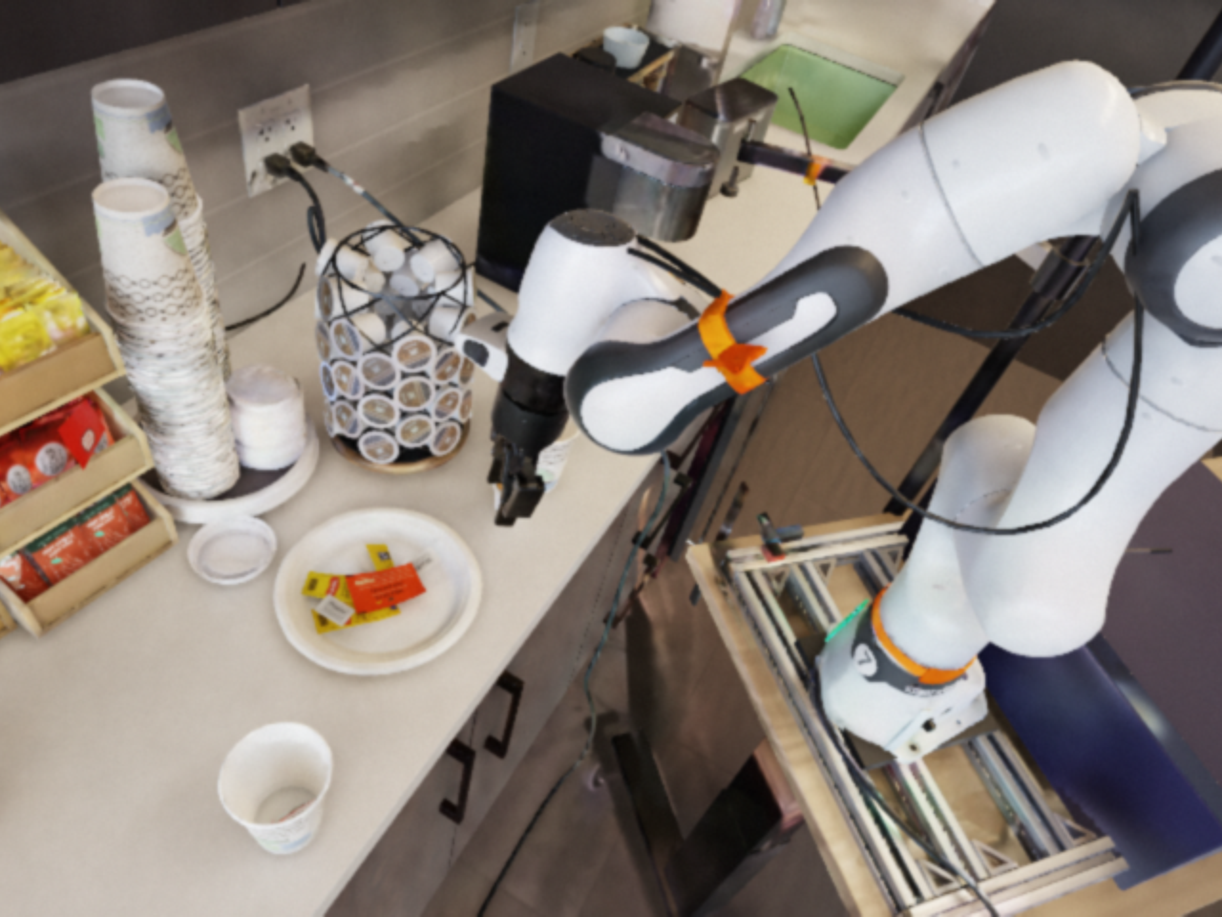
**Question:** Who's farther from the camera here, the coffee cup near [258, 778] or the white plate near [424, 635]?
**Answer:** The white plate

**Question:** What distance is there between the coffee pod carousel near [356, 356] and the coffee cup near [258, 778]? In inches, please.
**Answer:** Roughly 17.6 inches

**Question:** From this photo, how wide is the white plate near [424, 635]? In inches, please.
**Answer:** Roughly 8.9 inches

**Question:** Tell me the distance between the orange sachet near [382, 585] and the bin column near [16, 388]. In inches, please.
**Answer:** Roughly 16.0 inches

